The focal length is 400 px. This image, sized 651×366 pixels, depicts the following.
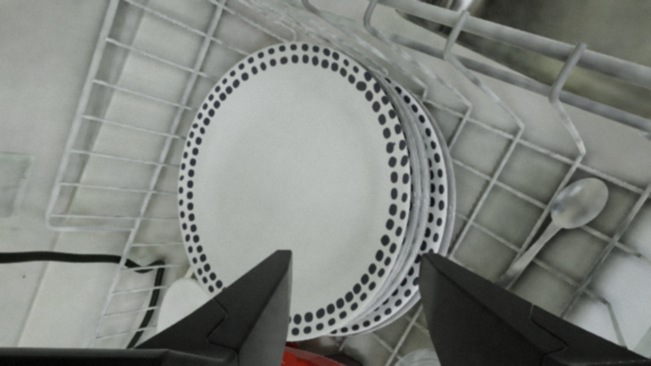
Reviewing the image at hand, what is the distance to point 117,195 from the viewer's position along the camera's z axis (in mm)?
466

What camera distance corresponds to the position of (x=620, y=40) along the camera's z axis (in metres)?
0.405

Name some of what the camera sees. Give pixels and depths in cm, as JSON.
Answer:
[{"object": "black power cord", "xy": [9, 257], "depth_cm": 34.5}, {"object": "metal spoon", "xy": [579, 198], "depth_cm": 28.8}, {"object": "white patterned plate", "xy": [298, 184], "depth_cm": 36.2}, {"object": "white wire dish rack", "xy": [435, 12], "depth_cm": 16.8}]

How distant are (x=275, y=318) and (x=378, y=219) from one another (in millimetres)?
230

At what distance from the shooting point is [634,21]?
0.400 meters

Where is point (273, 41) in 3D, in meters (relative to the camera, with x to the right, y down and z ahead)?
(-0.063, -0.172, 0.485)

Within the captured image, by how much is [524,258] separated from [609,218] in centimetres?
6.4

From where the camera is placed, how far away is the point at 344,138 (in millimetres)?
337

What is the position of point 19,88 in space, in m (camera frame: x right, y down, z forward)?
(-0.266, -0.082, 0.348)

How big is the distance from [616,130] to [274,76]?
27.6cm

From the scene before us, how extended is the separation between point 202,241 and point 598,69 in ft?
1.205

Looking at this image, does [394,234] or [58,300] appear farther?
[58,300]

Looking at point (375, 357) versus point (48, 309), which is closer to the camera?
point (375, 357)

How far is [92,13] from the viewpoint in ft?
1.158

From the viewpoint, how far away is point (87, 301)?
0.530 metres

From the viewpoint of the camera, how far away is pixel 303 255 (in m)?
0.355

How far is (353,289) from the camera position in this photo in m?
0.311

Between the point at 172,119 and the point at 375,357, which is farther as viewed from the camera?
the point at 172,119
